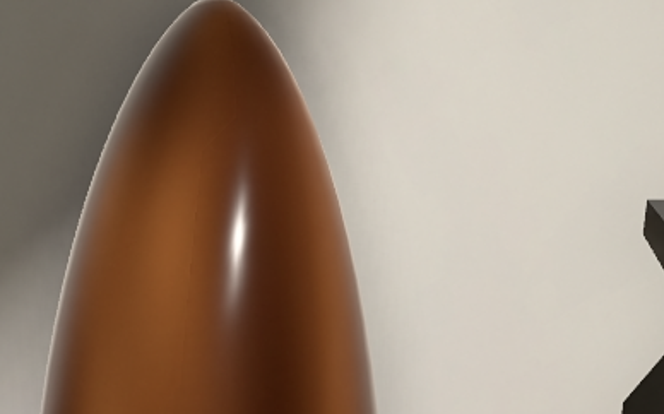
Distance of point (303, 377) from the lens (cm)? -> 12.4 centimetres
Can you measure point (225, 125) to point (247, 248) (cm)? -> 1.4 centimetres
Between point (303, 377) and point (59, 334), what's the distance (cm)? -> 2.7 centimetres
Guess how far point (257, 257) is from the lens. Answer in cm. -> 12.5 centimetres
Give me the direct distance from point (257, 257) to point (134, 141). Answer in cm. -> 2.0 centimetres
Given 5 centimetres, is point (225, 125) nearer the camera than that? Answer yes or no. -> No
Let me know the depth of point (134, 141). Answer in cm. -> 13.4 centimetres
